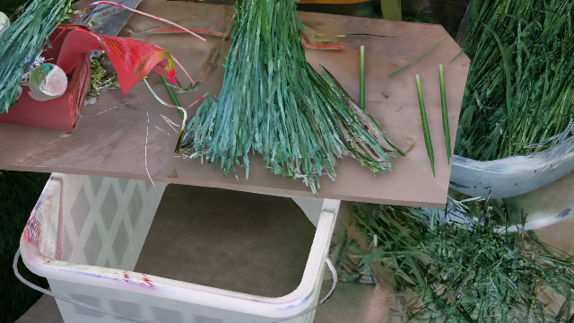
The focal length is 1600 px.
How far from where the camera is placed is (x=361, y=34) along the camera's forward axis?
107.41 inches

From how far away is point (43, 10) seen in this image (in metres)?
2.600

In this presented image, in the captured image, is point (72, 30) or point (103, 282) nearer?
point (103, 282)

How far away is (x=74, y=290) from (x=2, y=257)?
13.27 inches

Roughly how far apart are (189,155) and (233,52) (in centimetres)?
23.5

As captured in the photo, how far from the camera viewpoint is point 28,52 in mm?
2533

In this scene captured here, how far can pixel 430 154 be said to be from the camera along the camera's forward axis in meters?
2.505

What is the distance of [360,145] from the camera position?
8.265ft

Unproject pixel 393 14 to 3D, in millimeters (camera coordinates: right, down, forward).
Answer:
(207, -286, 3117)

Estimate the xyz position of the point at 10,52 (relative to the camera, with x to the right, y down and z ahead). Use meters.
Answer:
(-0.443, -0.175, 2.564)

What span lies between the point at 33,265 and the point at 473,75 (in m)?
1.033

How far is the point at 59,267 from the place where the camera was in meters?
2.378

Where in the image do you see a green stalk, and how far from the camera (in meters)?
(362, 48), 2.694 meters

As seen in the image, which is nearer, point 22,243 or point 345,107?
point 22,243

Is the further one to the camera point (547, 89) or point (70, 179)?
point (547, 89)

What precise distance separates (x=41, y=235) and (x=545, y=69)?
3.440 ft

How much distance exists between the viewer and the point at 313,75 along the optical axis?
2.640m

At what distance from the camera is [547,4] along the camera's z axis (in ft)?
9.996
